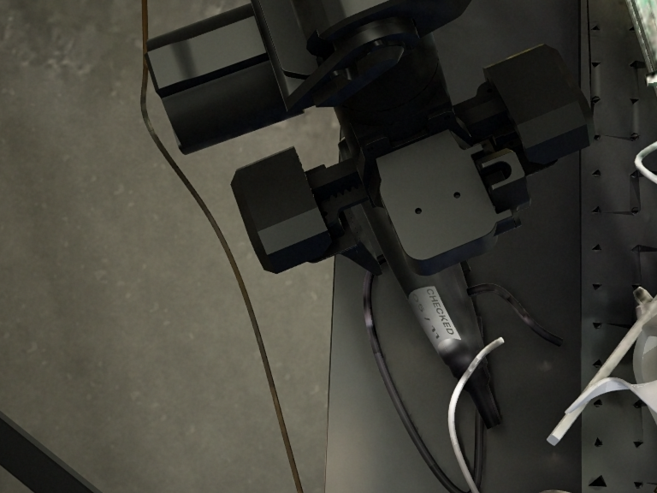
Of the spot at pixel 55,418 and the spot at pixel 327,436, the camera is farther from the spot at pixel 55,418.
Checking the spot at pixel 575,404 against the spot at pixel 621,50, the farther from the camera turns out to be the spot at pixel 621,50.
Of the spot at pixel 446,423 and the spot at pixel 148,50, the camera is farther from the spot at pixel 446,423.
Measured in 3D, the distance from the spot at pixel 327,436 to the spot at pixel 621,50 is 32.7 cm.
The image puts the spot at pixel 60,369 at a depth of 175.7 cm.
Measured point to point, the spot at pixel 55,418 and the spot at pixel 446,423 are 92.6 cm apart.
